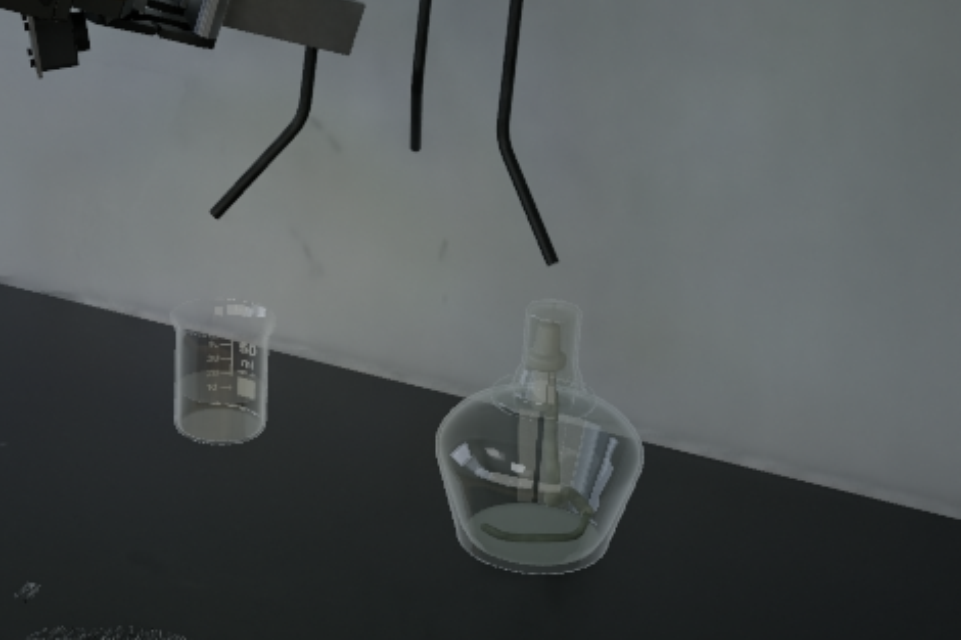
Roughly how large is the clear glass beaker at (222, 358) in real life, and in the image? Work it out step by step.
Physical size ~ 7.6 cm
Edges: (222, 296), (222, 443)
Size in pixels = 443 - 296 = 147 px
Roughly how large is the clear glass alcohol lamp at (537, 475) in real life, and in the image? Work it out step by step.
Physical size ~ 8.5 cm
Edges: (439, 464), (633, 487)
Size in pixels = sqrt((633 - 439)**2 + (487 - 464)**2) = 195 px
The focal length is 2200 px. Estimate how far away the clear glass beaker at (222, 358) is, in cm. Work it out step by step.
Depth = focal length * physical size / size in pixels = 2200 * 7.6 / 147 = 113.7 cm
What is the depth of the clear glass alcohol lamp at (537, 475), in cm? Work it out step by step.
Depth = focal length * physical size / size in pixels = 2200 * 8.5 / 195 = 95.9 cm
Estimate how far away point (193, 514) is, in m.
1.02
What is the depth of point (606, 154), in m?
1.10
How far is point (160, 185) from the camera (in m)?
1.23
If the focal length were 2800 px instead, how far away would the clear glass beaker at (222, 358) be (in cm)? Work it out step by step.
Depth = focal length * physical size / size in pixels = 2800 * 7.6 / 147 = 144.8 cm
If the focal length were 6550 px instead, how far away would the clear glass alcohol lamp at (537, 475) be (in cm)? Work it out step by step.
Depth = focal length * physical size / size in pixels = 6550 * 8.5 / 195 = 285.5 cm
